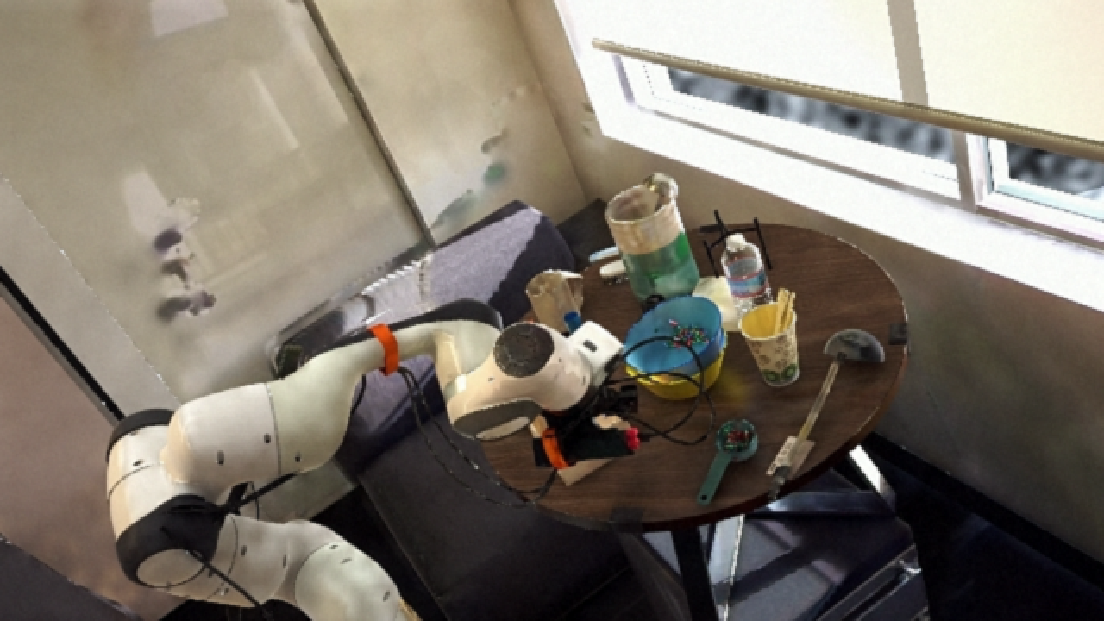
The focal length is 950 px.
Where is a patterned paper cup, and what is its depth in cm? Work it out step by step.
Location: (759, 326)
Edge pixels: (765, 303), (771, 385)
Apparent size = √((771 − 765)² + (385 − 303)²) = 82 px
Actual size ≈ 13.2 cm
Distance = focal length × actual size / apparent size = 950 × 13.2 / 82 = 152.9 cm
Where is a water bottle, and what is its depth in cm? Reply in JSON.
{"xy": [735, 268], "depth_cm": 154.2}
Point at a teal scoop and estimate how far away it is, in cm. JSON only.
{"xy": [716, 468], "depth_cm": 140.5}
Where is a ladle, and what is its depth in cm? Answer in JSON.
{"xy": [842, 340], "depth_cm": 145.2}
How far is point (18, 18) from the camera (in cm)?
239.4
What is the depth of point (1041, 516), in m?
2.181
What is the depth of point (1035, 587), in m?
2.199
